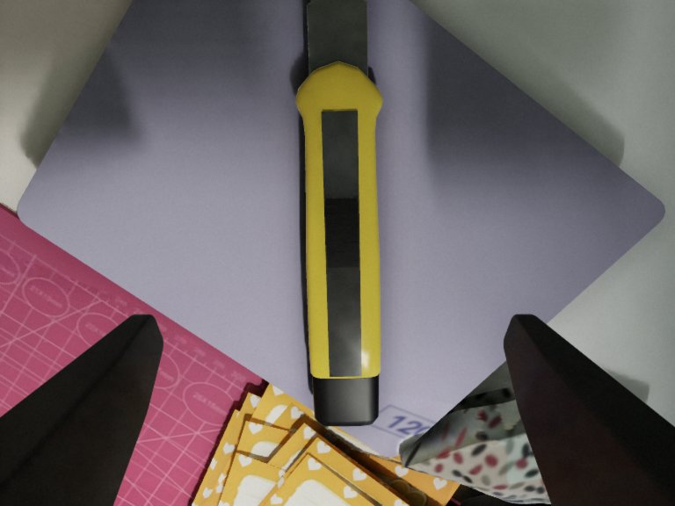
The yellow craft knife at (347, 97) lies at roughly 0.120 meters from the camera.
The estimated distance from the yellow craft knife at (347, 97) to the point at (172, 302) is 0.094 meters.
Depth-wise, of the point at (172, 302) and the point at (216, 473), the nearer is the point at (172, 302).
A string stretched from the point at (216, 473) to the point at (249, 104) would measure 0.161 meters.
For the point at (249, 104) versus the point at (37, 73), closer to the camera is the point at (249, 104).
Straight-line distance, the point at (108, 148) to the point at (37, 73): 0.061 meters.
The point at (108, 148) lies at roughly 0.135 meters from the camera.
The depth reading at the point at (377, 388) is 0.138 meters.
